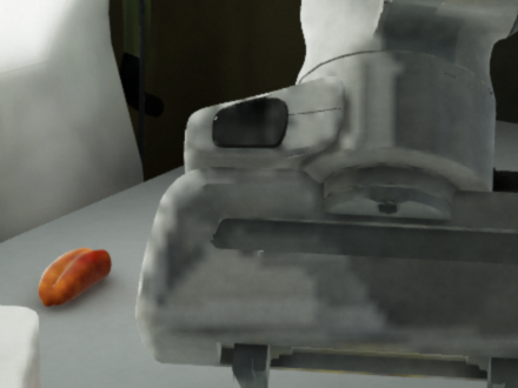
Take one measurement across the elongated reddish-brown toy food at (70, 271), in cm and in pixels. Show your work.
True span ≈ 2.5 cm
Edge pixels: (60, 256), (84, 291)
Apparent span = √((84 - 60)² + (291 - 256)²) = 42 px
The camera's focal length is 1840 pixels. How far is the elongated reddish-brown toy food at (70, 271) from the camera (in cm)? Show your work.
Distance = focal length · true span / apparent span = 1840 · 2.5 / 42 = 109.5 cm
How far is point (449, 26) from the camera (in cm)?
76.1
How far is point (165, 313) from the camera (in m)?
0.746
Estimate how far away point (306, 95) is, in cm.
76.1
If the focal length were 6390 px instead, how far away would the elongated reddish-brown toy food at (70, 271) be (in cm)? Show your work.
Distance = focal length · true span / apparent span = 6390 · 2.5 / 42 = 380.4 cm
